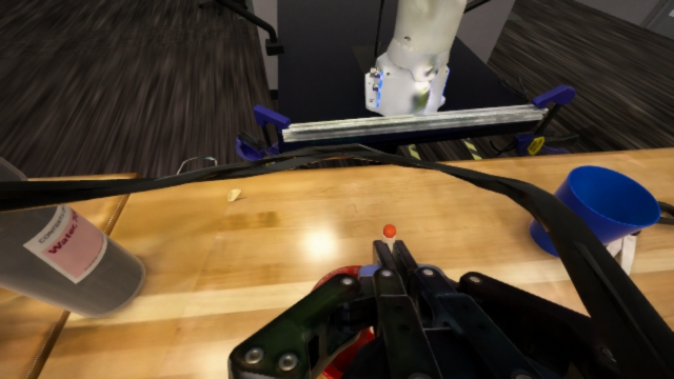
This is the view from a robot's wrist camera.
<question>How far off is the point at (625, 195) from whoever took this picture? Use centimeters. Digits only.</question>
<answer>29.9</answer>
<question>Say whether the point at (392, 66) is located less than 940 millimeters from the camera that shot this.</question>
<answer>yes</answer>
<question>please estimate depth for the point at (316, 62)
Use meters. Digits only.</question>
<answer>0.743</answer>
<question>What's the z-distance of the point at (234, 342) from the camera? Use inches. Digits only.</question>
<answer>10.8</answer>
